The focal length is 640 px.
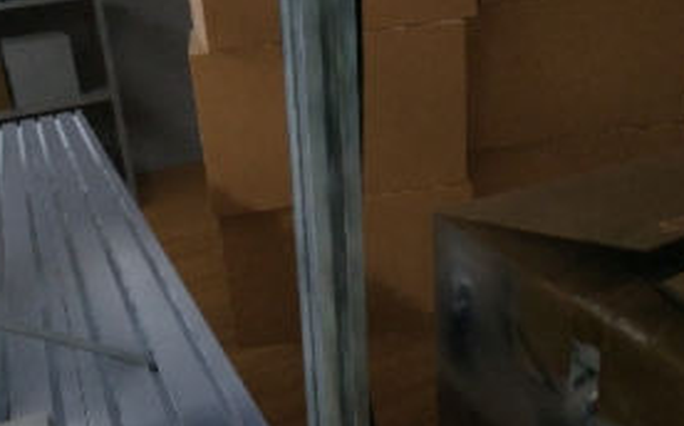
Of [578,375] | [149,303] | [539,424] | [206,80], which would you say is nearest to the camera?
[149,303]

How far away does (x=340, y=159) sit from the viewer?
0.343 meters

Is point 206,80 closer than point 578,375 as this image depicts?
No

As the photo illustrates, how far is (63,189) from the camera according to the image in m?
0.940

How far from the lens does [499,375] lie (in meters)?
0.952

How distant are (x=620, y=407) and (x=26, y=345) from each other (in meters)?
0.619

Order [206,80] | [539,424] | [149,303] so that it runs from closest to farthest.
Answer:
[149,303] < [539,424] < [206,80]

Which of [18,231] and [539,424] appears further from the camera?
[539,424]

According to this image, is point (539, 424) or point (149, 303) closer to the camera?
point (149, 303)

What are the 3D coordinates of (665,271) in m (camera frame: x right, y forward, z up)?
(0.376, 0.820, -0.065)

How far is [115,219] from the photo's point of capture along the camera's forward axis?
0.825 m

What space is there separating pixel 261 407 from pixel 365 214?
1.882ft

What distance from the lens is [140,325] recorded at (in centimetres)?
61.6

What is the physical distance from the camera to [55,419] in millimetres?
501

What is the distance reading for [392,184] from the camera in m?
1.761

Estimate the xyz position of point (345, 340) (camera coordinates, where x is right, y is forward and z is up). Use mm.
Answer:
(0, 387, -74)

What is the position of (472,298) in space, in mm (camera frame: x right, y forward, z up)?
(181, 964, -119)

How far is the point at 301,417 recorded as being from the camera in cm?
164.0

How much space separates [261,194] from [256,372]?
0.503 metres

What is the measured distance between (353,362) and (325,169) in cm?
12.2

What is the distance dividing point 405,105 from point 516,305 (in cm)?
90.2

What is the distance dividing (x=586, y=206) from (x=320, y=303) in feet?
2.232

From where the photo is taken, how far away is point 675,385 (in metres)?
0.678
